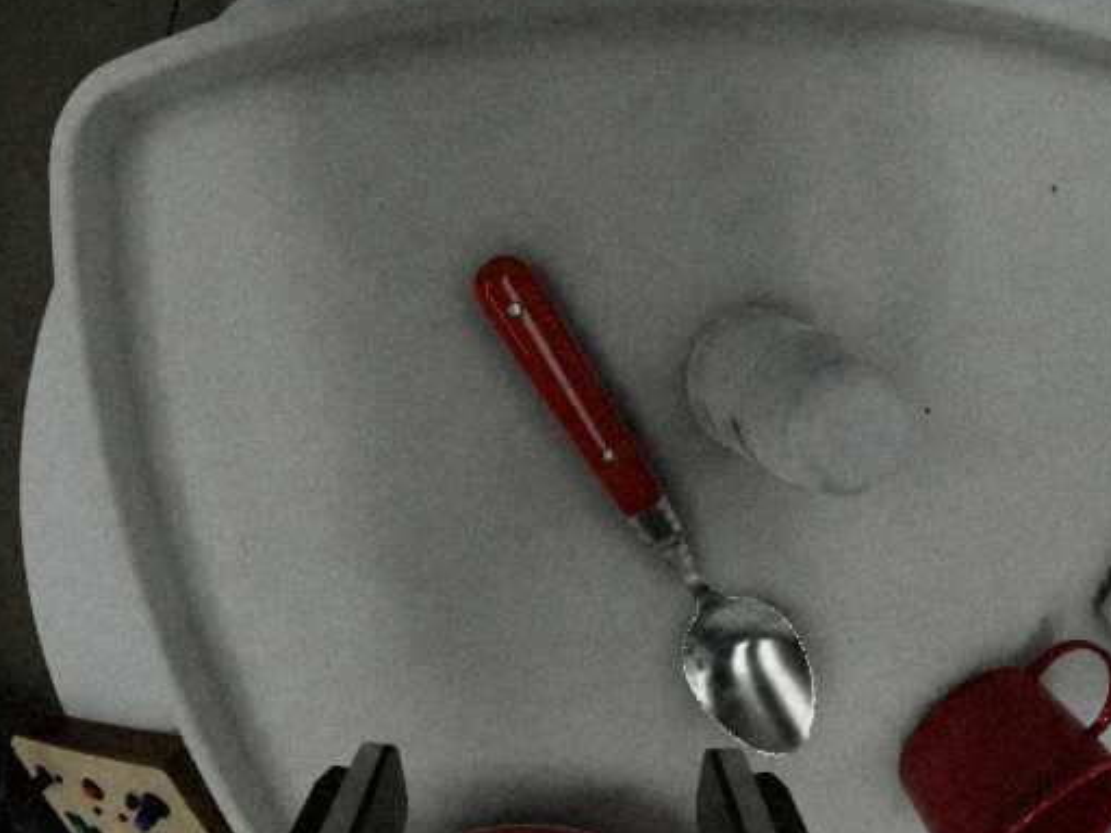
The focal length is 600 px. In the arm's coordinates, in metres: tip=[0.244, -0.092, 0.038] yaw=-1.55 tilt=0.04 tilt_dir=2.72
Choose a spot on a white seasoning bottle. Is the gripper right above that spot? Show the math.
White seasoning bottle: pixel (758, 398)
Going straight down, the gripper lands at: (561, 578)
Error right in the picture ≈ 0.044 m
Error up in the picture ≈ 0.070 m
Picture right, in the arm's axes = (cos(yaw), sin(yaw)) = (cos(-1.55), sin(-1.55)) = (0.021, -1.000)
Picture up, in the arm's axes = (-sin(yaw), cos(yaw)) = (1.000, 0.021)
Move = error right × picture right + error up × picture up = 0.044 × (0.021, -1.000) + 0.070 × (1.000, 0.021) = (0.071, -0.043) m
New position = tip + move = (0.244, -0.092) + (0.071, -0.043) = (0.315, -0.135) m
Distance to move = √(0.071² + (-0.043)²) = 0.083 m
Lined up (within 0.02 m)? 0.083 ≥ 0.02, so no
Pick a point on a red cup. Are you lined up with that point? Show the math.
Red cup: pixel (988, 805)
Going straight down, the gripper lands at: (561, 578)
Error right in the picture ≈ 0.154 m
Error up in the picture ≈ -0.078 m
Picture right, in the arm's axes = (cos(yaw), sin(yaw)) = (cos(-1.55), sin(-1.55)) = (0.021, -1.000)
Picture up, in the arm's axes = (-sin(yaw), cos(yaw)) = (1.000, 0.021)
Move = error right × picture right + error up × picture up = 0.154 × (0.021, -1.000) + (-0.078) × (1.000, 0.021) = (-0.075, -0.156) m
New position = tip + move = (0.244, -0.092) + (-0.075, -0.156) = (0.169, -0.248) m
Distance to move = √((-0.075)² + (-0.156)²) = 0.173 m
Lined up (within 0.02 m)? 0.173 ≥ 0.02, so no
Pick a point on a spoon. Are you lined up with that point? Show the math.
Spoon: pixel (764, 671)
Going straight down, the gripper lands at: (561, 578)
Error right in the picture ≈ 0.072 m
Error up in the picture ≈ -0.037 m
Picture right, in the arm's axes = (cos(yaw), sin(yaw)) = (cos(-1.55), sin(-1.55)) = (0.021, -1.000)
Picture up, in the arm's axes = (-sin(yaw), cos(yaw)) = (1.000, 0.021)
Move = error right × picture right + error up × picture up = 0.072 × (0.021, -1.000) + (-0.037) × (1.000, 0.021) = (-0.035, -0.073) m
New position = tip + move = (0.244, -0.092) + (-0.035, -0.073) = (0.209, -0.165) m
Distance to move = √((-0.035)² + (-0.073)²) = 0.081 m
Lined up (within 0.02 m)? 0.081 ≥ 0.02, so no
